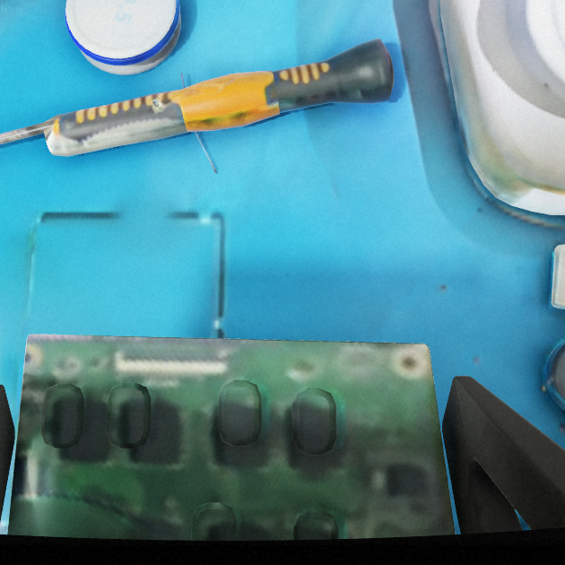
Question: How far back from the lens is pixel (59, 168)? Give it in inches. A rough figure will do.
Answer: 8

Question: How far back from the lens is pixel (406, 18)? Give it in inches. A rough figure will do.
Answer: 9

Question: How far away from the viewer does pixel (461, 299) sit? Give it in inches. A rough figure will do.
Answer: 8

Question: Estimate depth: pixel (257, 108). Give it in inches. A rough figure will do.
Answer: 8

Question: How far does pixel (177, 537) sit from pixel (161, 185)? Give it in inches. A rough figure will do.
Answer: 4

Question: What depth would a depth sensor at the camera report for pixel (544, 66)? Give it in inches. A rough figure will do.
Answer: 8

